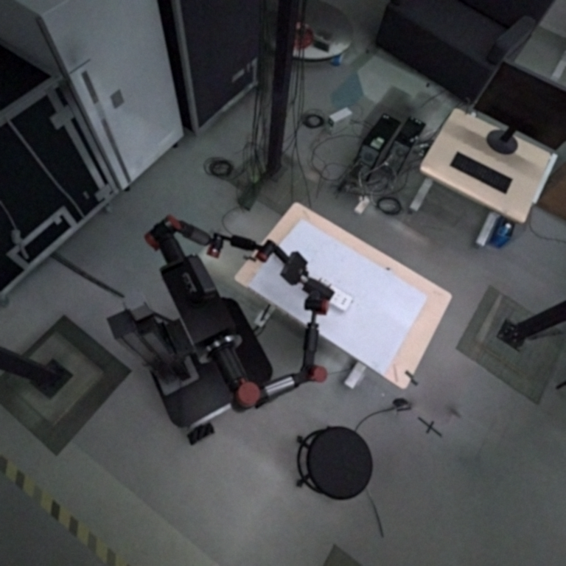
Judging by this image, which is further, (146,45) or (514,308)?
(514,308)

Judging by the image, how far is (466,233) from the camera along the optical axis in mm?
2966

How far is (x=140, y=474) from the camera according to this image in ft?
6.930

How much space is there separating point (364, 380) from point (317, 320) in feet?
2.550

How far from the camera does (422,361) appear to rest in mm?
2517

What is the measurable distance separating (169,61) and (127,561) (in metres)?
2.914

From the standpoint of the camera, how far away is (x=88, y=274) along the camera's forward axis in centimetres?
256.0

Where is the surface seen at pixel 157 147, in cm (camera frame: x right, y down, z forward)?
(-91.9, -99.5, 280.1)

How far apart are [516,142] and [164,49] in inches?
88.72

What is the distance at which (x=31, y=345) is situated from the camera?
2.346 metres

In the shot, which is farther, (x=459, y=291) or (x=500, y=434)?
(x=459, y=291)

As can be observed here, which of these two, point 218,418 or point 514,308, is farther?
point 514,308

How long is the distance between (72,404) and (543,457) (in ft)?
9.302

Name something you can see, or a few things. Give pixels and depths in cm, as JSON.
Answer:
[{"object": "stool", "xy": [341, 464], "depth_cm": 180.8}]

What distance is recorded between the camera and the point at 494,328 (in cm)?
263.9

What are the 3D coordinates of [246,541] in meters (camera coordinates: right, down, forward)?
(-0.193, 1.369, 2.029)

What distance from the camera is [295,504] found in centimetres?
211.8

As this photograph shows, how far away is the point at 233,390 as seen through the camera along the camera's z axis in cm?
132.1
